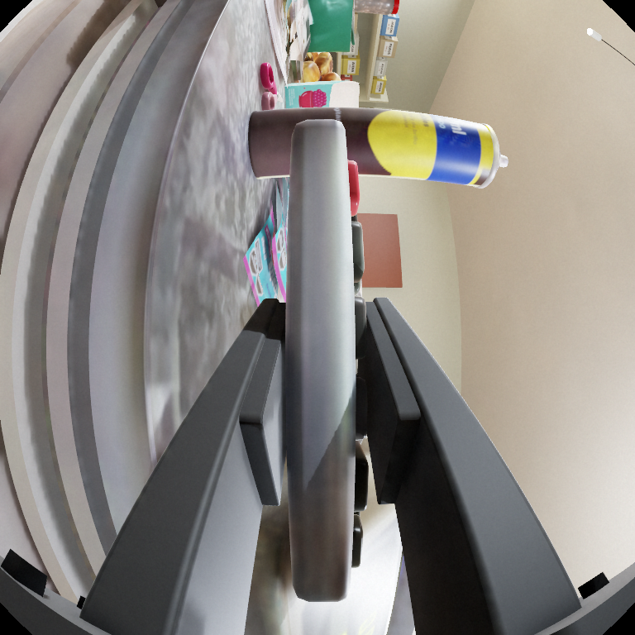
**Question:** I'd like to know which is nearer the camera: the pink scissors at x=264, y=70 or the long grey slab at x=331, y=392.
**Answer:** the long grey slab

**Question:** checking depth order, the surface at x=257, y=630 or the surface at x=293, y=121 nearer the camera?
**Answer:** the surface at x=257, y=630

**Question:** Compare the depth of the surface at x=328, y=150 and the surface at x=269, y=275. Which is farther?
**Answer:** the surface at x=269, y=275

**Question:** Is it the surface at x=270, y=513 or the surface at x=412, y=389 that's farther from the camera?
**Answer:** the surface at x=270, y=513

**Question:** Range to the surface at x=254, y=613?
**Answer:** about 0.072 meters

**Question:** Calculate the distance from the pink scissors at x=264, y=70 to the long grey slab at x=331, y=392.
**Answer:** about 0.283 meters

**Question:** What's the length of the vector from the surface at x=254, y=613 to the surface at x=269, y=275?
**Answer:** about 0.251 meters

